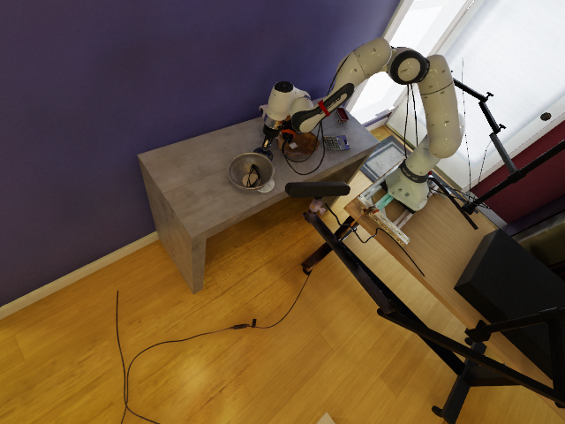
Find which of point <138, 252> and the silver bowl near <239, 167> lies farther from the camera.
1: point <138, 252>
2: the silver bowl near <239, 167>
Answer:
1
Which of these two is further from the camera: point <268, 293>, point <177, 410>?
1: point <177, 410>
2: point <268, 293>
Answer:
2
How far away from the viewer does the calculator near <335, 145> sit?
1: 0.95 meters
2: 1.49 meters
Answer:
2
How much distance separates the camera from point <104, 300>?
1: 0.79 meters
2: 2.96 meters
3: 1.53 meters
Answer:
3
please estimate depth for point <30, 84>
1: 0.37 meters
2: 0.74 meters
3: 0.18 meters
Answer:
2
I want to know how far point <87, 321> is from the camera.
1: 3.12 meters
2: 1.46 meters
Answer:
2
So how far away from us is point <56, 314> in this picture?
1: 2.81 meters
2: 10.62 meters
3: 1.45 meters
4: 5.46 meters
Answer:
3
